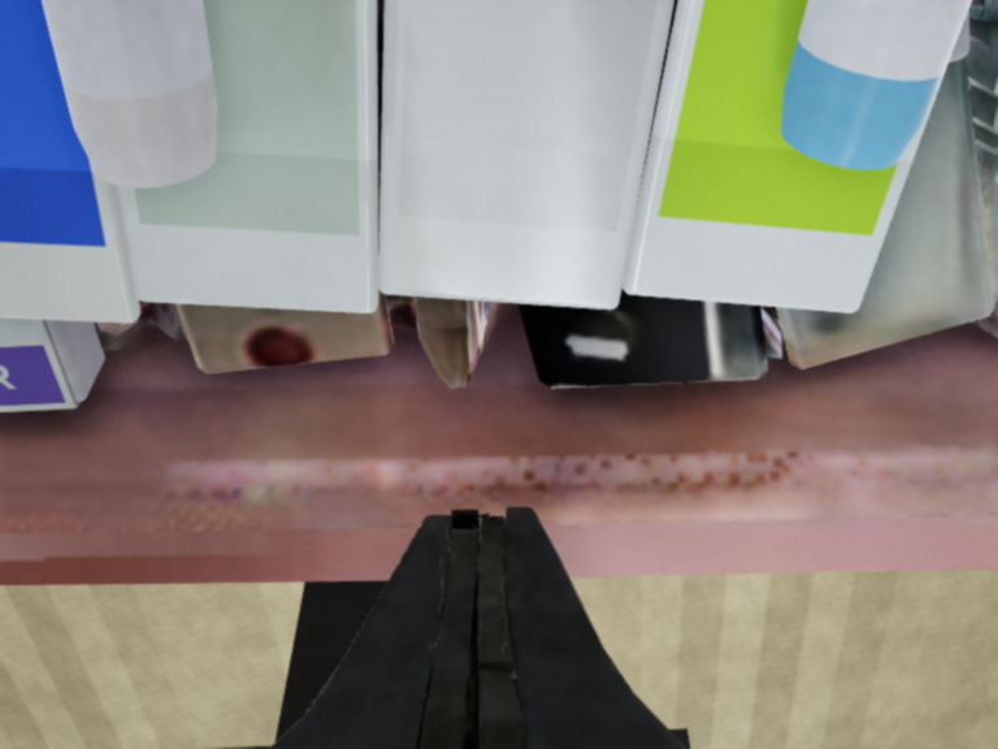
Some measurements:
- From the tips of the fingers, how far forward along the approach axis is the surface at (766, 451)?
- Something like 2 cm.
- Along the direction of approach, how far does the surface at (643, 190) lie ahead of the tips?
- Still 2 cm.
- Estimate the straight-line distance from the gripper tips to the white marker at (140, 96).
- 5 cm, roughly.
